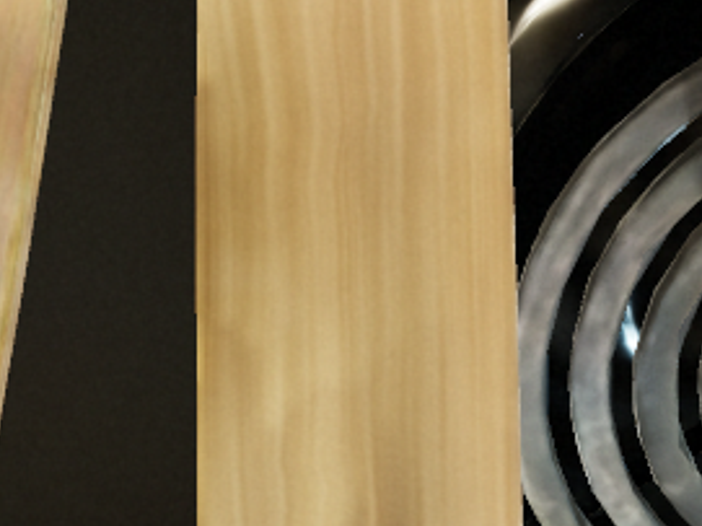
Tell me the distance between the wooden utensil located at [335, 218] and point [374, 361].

Approx. 0.011 m

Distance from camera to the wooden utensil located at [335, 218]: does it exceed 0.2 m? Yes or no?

No

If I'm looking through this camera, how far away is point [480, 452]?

Approx. 0.116 m

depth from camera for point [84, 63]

Approx. 0.278 m

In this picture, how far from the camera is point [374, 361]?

Approx. 0.118 m

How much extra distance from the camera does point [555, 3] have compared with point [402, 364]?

Approx. 0.151 m

